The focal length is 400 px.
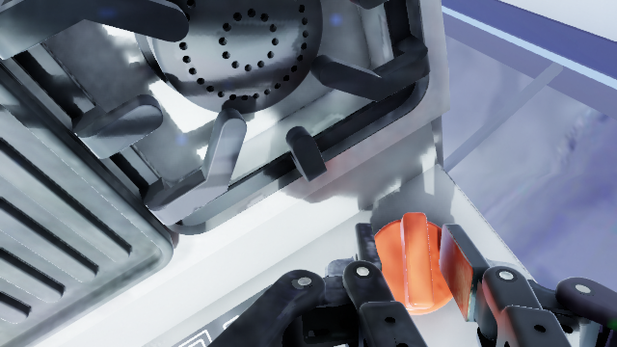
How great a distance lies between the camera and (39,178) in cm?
12.0

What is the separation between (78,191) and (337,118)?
0.104 meters

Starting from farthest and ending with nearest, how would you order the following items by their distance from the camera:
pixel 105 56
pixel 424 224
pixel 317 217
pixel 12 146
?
pixel 317 217
pixel 424 224
pixel 105 56
pixel 12 146

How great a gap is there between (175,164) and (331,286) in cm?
9.3

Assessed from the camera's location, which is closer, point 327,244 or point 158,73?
point 158,73

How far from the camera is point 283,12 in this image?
13.1cm

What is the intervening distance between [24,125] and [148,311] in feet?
0.341

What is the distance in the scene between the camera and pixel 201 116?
17.0 centimetres

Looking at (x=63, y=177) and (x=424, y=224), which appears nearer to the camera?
(x=63, y=177)

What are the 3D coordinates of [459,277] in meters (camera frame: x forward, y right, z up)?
(0.145, 0.055, -0.038)

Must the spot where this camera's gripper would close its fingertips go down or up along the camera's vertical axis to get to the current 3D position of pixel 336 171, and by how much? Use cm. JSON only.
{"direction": "up", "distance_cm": 3.0}

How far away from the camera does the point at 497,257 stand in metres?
0.185

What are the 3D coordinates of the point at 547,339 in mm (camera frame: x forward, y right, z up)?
(90, 54, -38)

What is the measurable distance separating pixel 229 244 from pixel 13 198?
0.081 m

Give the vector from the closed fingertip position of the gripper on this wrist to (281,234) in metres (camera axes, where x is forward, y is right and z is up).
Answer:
(0.017, -0.054, 0.001)

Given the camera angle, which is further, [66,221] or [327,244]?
[327,244]

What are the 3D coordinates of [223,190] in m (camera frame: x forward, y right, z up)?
(0.145, -0.031, -0.006)

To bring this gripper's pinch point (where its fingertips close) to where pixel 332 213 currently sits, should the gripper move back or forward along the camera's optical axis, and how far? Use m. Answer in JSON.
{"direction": "forward", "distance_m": 0.023}

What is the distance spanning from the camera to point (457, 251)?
14.7 centimetres

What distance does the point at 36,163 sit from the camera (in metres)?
0.119

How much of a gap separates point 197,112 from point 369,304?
0.357 ft

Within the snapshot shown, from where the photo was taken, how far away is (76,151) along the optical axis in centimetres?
11.9

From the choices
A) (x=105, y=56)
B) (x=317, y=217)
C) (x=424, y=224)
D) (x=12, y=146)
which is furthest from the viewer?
(x=317, y=217)

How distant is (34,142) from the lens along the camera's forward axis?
11.6 centimetres

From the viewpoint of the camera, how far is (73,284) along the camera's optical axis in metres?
0.151

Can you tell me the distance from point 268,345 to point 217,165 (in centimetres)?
6.5

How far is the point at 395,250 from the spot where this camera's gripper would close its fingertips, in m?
0.012
